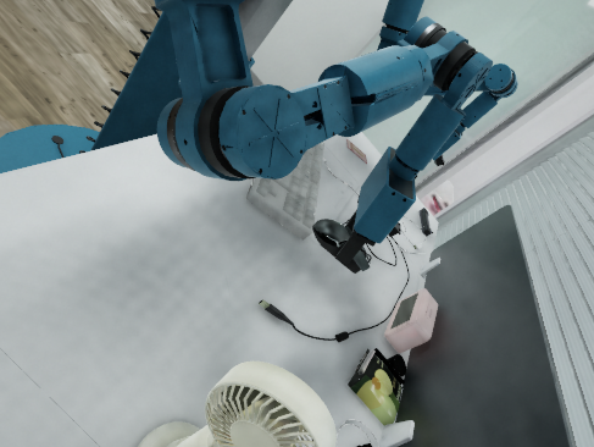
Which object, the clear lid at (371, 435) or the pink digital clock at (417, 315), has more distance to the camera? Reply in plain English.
Probably the pink digital clock.
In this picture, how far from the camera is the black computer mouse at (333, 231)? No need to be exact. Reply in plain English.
Depth: 24 in.
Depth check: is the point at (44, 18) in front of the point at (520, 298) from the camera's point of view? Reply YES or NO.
NO
